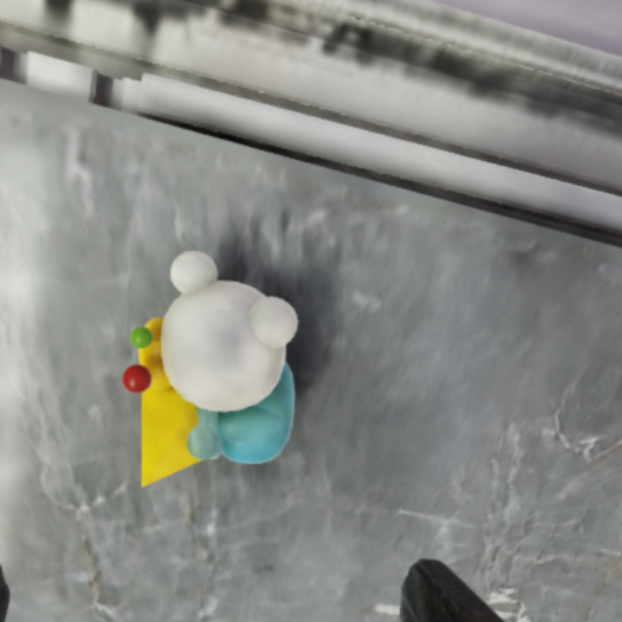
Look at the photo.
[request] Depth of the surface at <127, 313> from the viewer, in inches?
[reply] About 6.3 in.
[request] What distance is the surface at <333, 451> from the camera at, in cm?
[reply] About 18.8 cm.
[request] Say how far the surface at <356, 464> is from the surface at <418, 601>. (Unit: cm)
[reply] About 10.0 cm.
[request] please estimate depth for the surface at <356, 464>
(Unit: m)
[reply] About 0.191 m.
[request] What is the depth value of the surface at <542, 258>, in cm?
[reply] About 18.3 cm.
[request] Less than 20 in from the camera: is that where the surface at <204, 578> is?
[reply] Yep.
